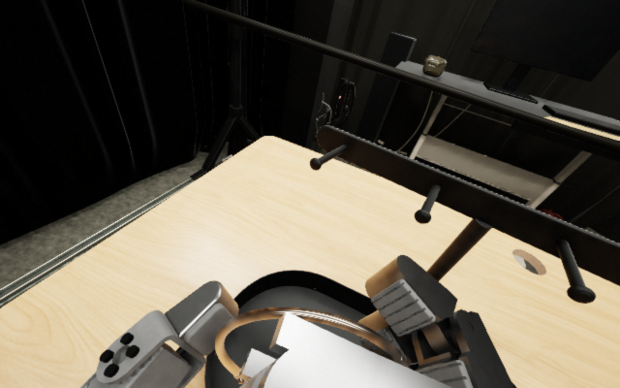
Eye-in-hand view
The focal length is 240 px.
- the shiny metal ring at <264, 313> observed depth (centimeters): 8.6
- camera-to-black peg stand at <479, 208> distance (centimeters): 14.1
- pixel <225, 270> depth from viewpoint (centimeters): 28.1
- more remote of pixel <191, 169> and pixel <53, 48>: pixel <191, 169>
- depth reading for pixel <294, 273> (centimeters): 26.3
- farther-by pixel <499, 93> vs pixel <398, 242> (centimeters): 86.0
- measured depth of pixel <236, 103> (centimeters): 129.8
